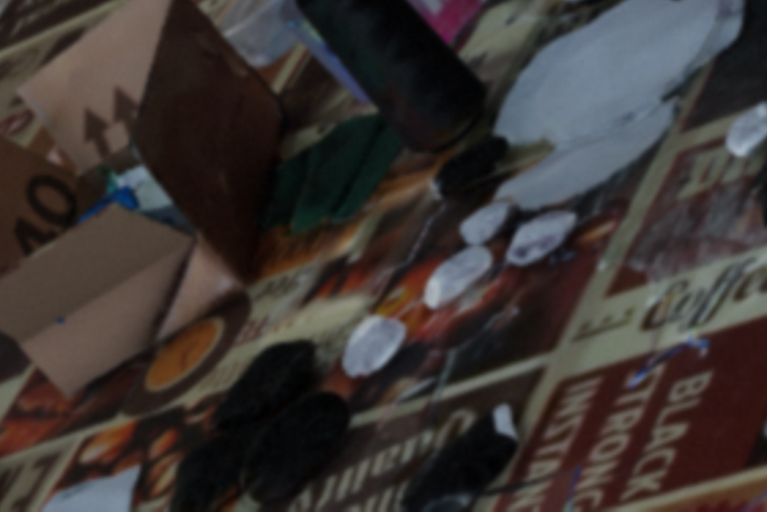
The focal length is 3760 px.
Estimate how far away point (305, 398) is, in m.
1.642
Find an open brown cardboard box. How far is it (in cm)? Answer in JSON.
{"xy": [182, 116], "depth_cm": 185.2}
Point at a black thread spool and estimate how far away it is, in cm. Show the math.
Position in the image: (439, 116)
Edge pixels: (353, 76), (421, 14)
Size in pixels = sqrt((421 - 353)**2 + (76 - 14)**2) = 92 px
Physical size ~ 4.3 cm
Depth = focal length * physical size / size in pixels = 3760 * 4.3 / 92 = 175.7 cm
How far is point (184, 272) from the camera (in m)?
1.816
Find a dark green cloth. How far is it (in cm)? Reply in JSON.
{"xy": [305, 182], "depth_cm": 187.0}
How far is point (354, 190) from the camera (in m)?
1.818
